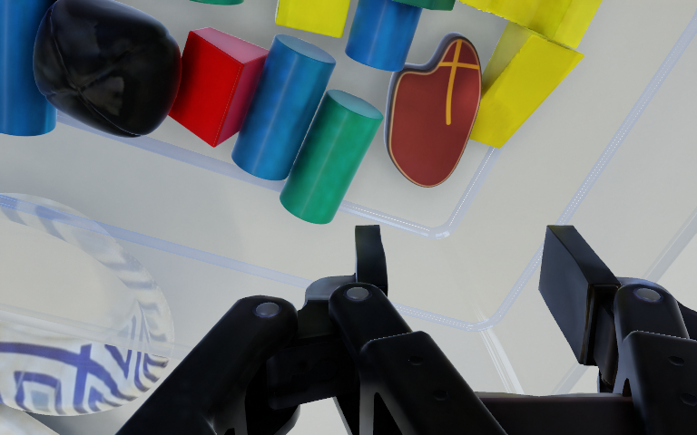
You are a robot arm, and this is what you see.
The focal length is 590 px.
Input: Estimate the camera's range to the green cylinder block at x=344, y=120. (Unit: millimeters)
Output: About 264 millimeters.
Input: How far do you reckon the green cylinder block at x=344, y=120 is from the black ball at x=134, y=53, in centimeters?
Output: Close to 9.1 centimeters.
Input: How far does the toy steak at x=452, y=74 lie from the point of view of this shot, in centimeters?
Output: Around 27.6 centimeters.
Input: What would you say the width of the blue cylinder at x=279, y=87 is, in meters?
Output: 0.029 meters, roughly.
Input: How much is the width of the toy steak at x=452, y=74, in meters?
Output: Approximately 0.045 meters.
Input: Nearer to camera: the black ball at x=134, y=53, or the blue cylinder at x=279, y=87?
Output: the black ball
